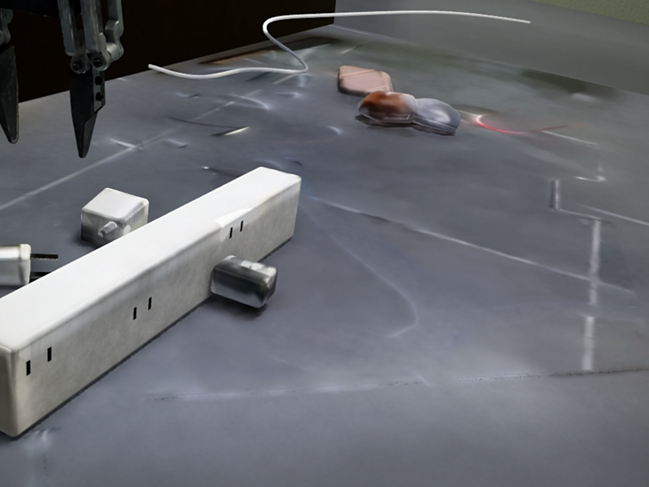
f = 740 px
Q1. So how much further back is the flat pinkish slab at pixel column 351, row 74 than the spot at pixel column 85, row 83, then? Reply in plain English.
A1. Seen from the camera, the flat pinkish slab at pixel column 351, row 74 lies further off than the spot at pixel column 85, row 83 by about 0.595m.

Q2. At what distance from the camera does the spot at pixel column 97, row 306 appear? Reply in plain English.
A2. Measured from the camera, the spot at pixel column 97, row 306 is 0.356m away.

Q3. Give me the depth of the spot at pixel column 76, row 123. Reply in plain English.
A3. Measured from the camera, the spot at pixel column 76, row 123 is 0.433m away.

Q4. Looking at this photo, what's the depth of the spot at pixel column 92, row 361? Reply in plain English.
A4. The distance between the lens and the spot at pixel column 92, row 361 is 0.367m.

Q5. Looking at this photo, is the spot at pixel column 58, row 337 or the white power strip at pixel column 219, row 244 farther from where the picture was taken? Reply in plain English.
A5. Measured from the camera, the farther of the spot at pixel column 58, row 337 and the white power strip at pixel column 219, row 244 is the white power strip at pixel column 219, row 244.

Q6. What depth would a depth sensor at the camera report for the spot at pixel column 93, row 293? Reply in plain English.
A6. The depth of the spot at pixel column 93, row 293 is 0.357m.

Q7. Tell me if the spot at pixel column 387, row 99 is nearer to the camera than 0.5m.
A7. No

